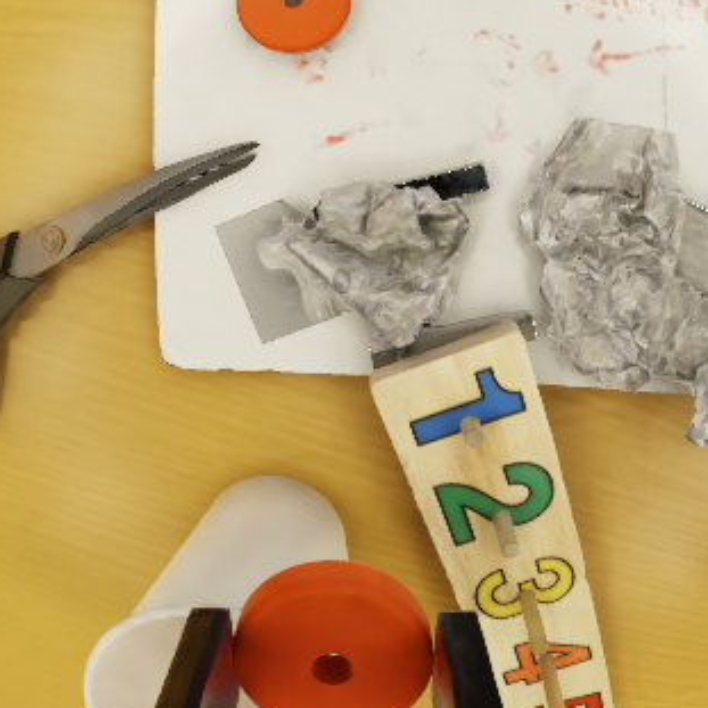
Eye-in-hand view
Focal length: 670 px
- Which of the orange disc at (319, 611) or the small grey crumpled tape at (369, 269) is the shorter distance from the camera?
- The orange disc
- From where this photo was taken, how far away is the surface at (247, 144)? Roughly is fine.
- Around 22 centimeters
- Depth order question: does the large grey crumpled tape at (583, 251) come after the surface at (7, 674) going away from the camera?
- No
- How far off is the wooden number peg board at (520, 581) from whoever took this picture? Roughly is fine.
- Around 25 centimeters
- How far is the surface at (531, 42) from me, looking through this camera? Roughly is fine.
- Around 21 centimeters
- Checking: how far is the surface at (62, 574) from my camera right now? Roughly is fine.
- Around 28 centimeters
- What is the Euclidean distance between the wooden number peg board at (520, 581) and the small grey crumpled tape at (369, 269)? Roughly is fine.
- Around 13 centimeters
